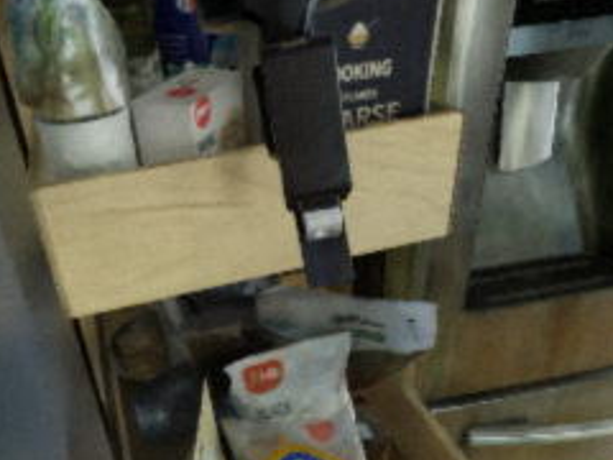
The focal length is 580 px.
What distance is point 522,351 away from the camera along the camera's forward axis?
0.739m

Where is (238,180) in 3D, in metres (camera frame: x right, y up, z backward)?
(-0.055, 0.030, -0.420)

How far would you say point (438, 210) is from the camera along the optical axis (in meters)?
0.502

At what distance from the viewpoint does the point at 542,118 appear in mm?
733

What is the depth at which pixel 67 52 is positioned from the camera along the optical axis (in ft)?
1.199

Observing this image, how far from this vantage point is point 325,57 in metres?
0.218

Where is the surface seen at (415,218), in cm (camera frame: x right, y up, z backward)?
(8.0, 0.2, -49.6)

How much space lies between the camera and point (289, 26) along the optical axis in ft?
0.809

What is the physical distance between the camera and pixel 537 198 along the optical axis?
795 mm

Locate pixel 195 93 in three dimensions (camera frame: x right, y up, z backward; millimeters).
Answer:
(-89, 95, -438)

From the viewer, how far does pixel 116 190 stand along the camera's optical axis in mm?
387

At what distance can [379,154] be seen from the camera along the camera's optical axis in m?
0.457
